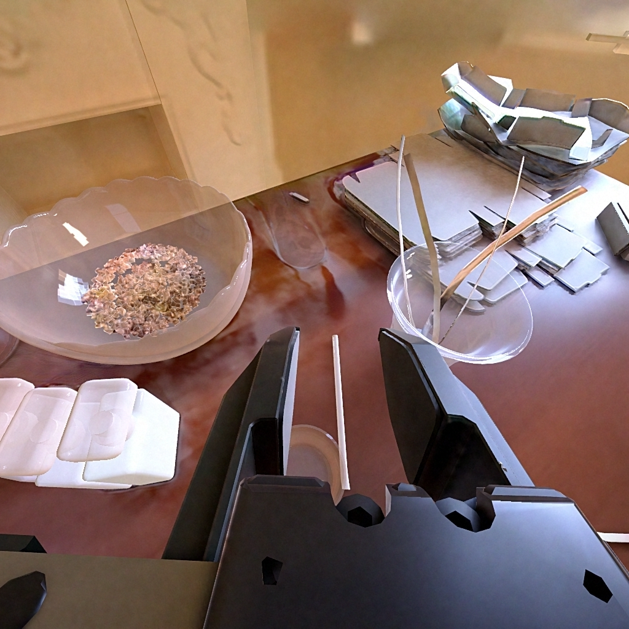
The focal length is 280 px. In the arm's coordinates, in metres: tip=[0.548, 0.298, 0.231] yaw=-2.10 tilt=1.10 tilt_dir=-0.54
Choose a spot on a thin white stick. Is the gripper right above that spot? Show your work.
Thin white stick: at (340, 439)
Where the gripper would land: (319, 419)
Gap right in the image ≈ 0.016 m
Gap up in the image ≈ -0.015 m
Image right, in the arm's axes = (cos(yaw), sin(yaw)) = (cos(-2.10), sin(-2.10)) = (-0.505, -0.863)
Image up, in the arm's axes = (-sin(yaw), cos(yaw)) = (0.863, -0.505)
Move = gap right × image right + gap up × image up = 0.016 × (-0.505, -0.863) + (-0.015) × (0.863, -0.505) = (-0.021, -0.006) m
Target = tip + move = (0.548, 0.298) + (-0.021, -0.006) = (0.527, 0.292) m
Distance to move = √((-0.021)² + (-0.006)²) = 0.022 m
Lined up (within 0.02 m)? 0.022 ≥ 0.02, so no
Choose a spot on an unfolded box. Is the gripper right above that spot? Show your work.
Unfolded box: at (542, 131)
Where the gripper would land: (319, 419)
Gap right in the image ≈ 0.270 m
Gap up in the image ≈ 0.352 m
Image right, in the arm's axes = (cos(yaw), sin(yaw)) = (cos(-2.10), sin(-2.10)) = (-0.505, -0.863)
Image up, in the arm's axes = (-sin(yaw), cos(yaw)) = (0.863, -0.505)
Move = gap right × image right + gap up × image up = 0.270 × (-0.505, -0.863) + 0.352 × (0.863, -0.505) = (0.167, -0.411) m
Target = tip + move = (0.548, 0.298) + (0.167, -0.411) = (0.715, -0.113) m
Distance to move = √(0.167² + (-0.411)²) = 0.444 m
Lined up (within 0.02 m)? 0.444 ≥ 0.02, so no
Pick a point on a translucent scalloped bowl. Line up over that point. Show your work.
Translucent scalloped bowl: at (91, 225)
Where the gripper would land: (319, 419)
Gap right in the image ≈ -0.236 m
Gap up in the image ≈ 0.164 m
Image right, in the arm's axes = (cos(yaw), sin(yaw)) = (cos(-2.10), sin(-2.10)) = (-0.505, -0.863)
Image up, in the arm's axes = (-sin(yaw), cos(yaw)) = (0.863, -0.505)
Move = gap right × image right + gap up × image up = -0.236 × (-0.505, -0.863) + 0.164 × (0.863, -0.505) = (0.261, 0.121) m
Target = tip + move = (0.548, 0.298) + (0.261, 0.121) = (0.809, 0.419) m
Distance to move = √(0.261² + 0.121²) = 0.288 m
Lined up before the move (within 0.02 m)? 0.288 ≥ 0.02, so no
